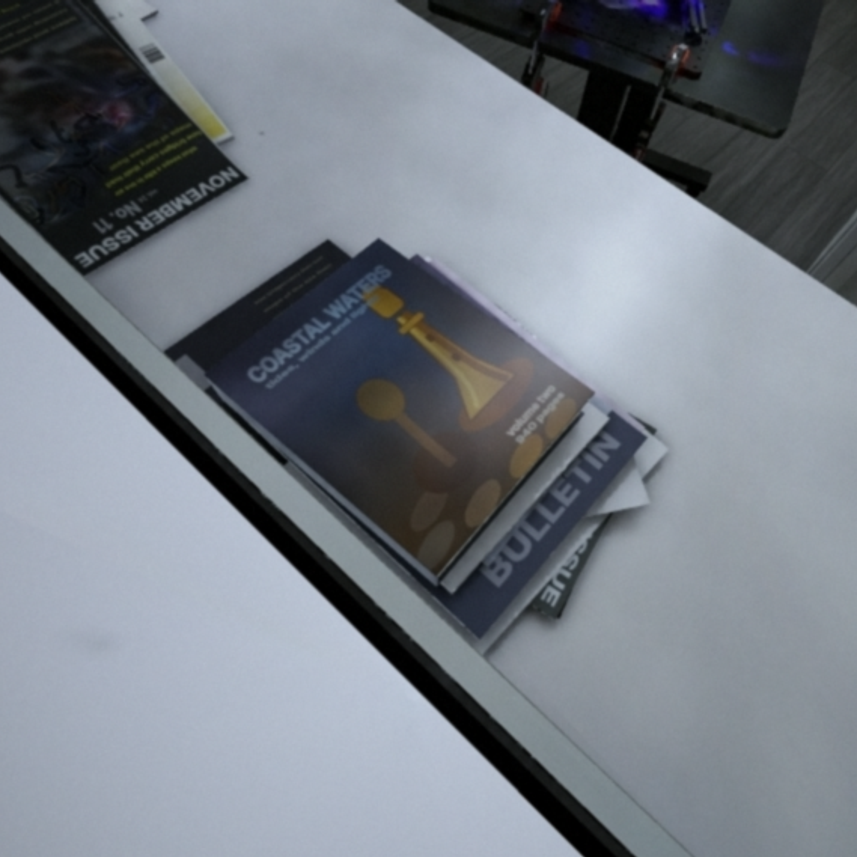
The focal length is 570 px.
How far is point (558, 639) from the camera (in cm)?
45.4
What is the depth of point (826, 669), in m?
0.468
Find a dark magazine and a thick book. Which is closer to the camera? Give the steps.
Dark magazine: pixel (83, 107), depth ≈ 58.4 cm
Thick book: pixel (439, 430), depth ≈ 42.8 cm
Compare the depths: 42.8 < 58.4
Answer: thick book
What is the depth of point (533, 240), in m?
0.634
